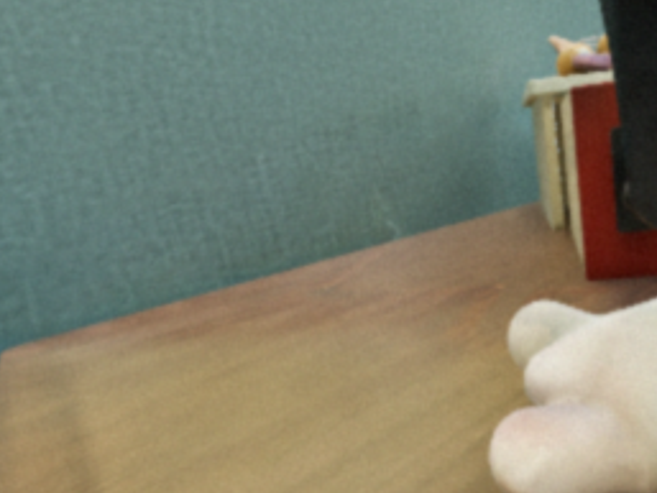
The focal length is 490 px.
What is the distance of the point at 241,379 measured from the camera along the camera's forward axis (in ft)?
0.590

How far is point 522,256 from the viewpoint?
10.11 inches

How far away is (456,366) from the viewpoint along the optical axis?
148 millimetres

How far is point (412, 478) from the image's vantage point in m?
0.104

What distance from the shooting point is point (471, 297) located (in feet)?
0.682

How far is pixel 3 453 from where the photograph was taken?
169 mm

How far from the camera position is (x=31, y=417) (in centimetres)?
19.1

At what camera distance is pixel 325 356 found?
7.15 inches

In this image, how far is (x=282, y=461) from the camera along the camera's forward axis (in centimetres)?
12.5
